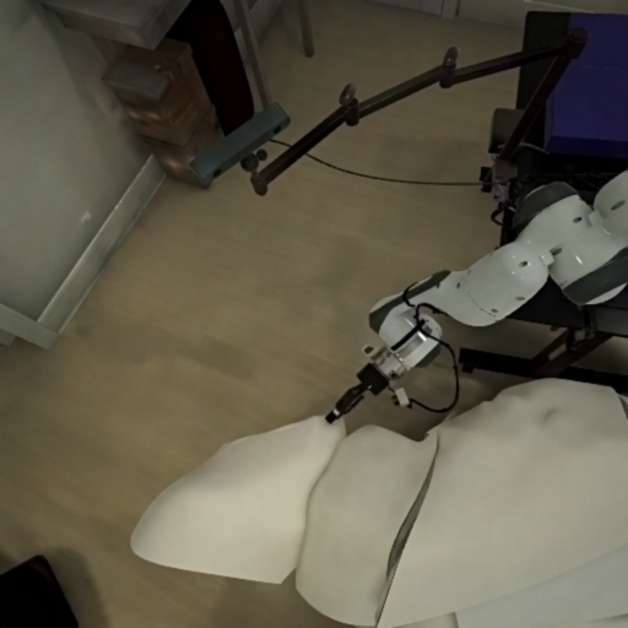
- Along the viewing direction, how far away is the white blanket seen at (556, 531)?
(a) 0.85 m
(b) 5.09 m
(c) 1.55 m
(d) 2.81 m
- a
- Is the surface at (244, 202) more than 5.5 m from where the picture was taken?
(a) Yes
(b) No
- b
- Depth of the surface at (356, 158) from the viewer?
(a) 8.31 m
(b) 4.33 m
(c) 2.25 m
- c
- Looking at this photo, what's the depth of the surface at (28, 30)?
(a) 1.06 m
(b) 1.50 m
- b
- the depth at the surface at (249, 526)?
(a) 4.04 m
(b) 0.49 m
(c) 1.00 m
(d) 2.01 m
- c
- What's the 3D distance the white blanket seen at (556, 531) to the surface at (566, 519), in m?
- 0.03 m
